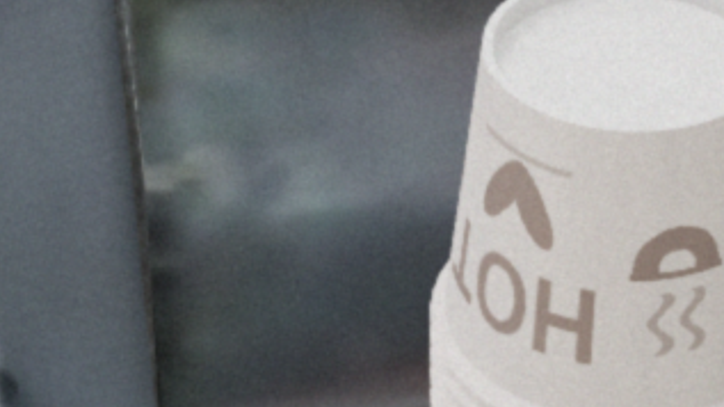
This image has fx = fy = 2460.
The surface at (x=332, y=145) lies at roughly forty-nine centimetres from the camera.
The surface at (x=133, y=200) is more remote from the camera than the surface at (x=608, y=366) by eight centimetres.
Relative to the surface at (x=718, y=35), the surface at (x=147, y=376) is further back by ten centimetres.
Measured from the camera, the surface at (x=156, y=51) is fifty-one centimetres away.
